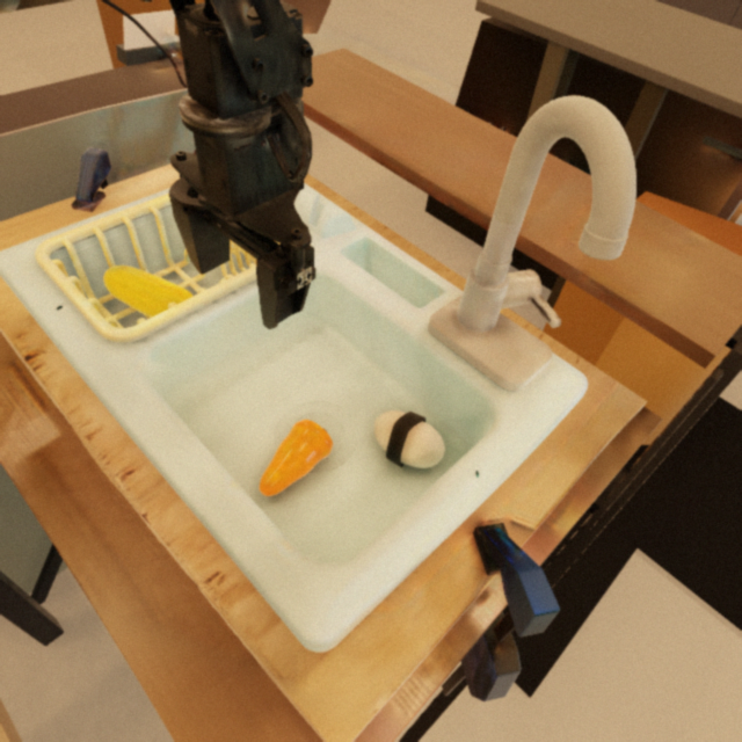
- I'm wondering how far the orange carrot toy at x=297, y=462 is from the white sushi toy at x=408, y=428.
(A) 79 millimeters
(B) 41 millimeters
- A
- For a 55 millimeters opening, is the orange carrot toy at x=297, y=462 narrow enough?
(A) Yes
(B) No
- A
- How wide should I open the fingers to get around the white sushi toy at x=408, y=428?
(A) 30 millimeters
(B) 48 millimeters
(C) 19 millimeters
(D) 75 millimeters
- B
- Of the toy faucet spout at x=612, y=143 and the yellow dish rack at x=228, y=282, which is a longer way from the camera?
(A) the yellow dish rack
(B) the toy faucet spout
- A
